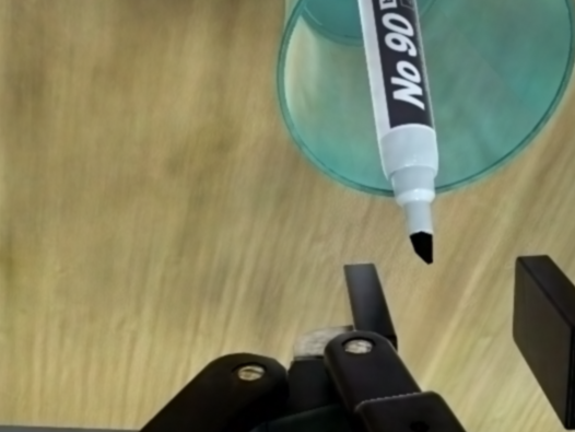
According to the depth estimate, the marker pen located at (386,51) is 21 cm from the camera.
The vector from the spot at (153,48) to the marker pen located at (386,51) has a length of 9 cm.
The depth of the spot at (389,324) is 14 cm.
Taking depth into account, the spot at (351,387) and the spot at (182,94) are 18 cm apart.
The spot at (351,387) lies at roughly 11 cm from the camera.
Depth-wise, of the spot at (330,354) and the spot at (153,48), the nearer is the spot at (330,354).
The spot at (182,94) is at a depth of 28 cm.
